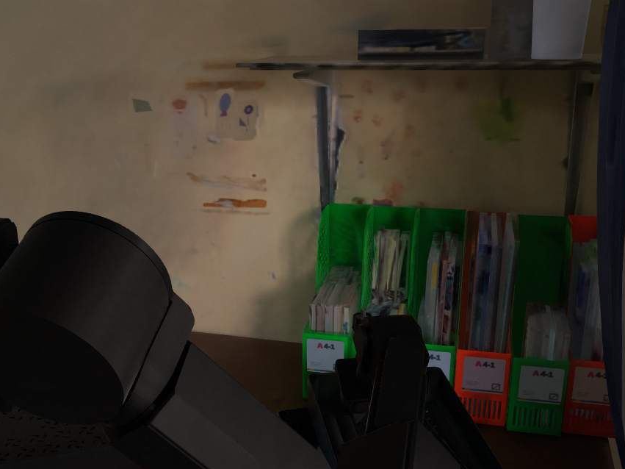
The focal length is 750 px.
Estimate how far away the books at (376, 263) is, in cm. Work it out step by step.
True size ≈ 16.5 cm
Endpoints: (373, 303), (379, 225)
Apparent size = √((379 - 373)² + (303 - 225)²) = 78 px
Distance from the camera = focal length × true size / apparent size = 750 × 16.5 / 78 = 158.7 cm
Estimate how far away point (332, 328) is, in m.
1.445
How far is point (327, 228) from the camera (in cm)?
162.2
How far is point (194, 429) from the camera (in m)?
0.543
